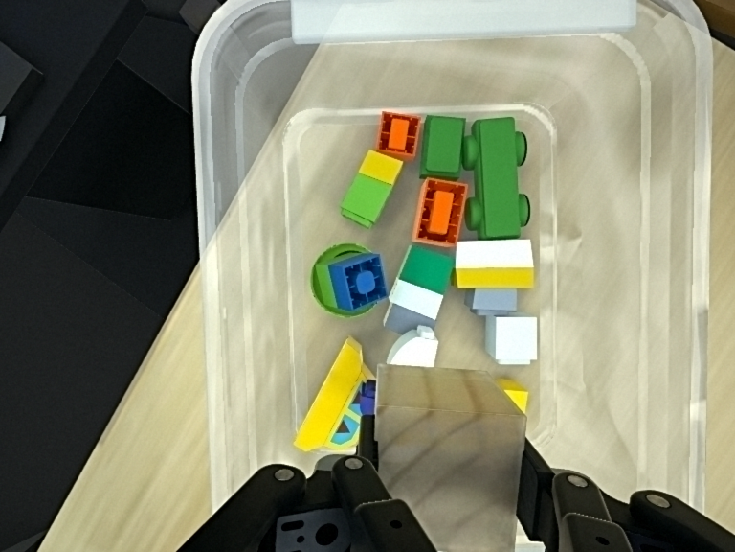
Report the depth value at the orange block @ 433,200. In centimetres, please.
approximately 31.0 centimetres

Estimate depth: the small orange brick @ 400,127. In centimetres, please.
approximately 32.4 centimetres

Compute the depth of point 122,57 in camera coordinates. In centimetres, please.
approximately 105.0 centimetres

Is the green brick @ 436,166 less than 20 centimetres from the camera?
no

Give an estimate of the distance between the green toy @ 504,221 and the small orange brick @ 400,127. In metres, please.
approximately 0.113 metres

